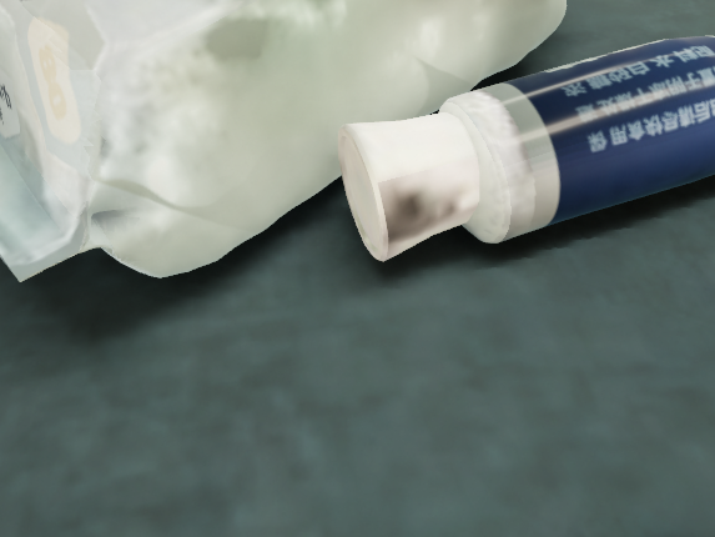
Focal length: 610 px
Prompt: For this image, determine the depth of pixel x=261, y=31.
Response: roughly 11.9 cm

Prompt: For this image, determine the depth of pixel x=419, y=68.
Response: roughly 15.8 cm

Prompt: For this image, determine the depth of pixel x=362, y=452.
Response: roughly 11.9 cm

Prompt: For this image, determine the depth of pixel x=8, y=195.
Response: roughly 12.3 cm

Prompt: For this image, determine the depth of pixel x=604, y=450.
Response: roughly 11.6 cm

